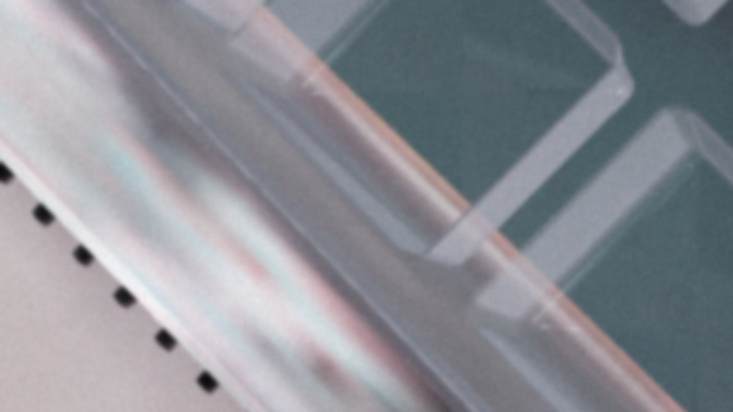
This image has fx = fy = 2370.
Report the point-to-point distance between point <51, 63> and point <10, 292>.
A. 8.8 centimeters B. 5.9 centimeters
A
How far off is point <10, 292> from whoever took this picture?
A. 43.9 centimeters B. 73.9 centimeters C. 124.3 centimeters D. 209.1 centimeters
A
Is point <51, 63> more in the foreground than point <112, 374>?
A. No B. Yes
B
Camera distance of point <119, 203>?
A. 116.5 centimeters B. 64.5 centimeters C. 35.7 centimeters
C
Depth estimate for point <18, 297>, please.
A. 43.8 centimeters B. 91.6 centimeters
A
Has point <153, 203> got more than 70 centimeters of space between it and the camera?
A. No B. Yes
A
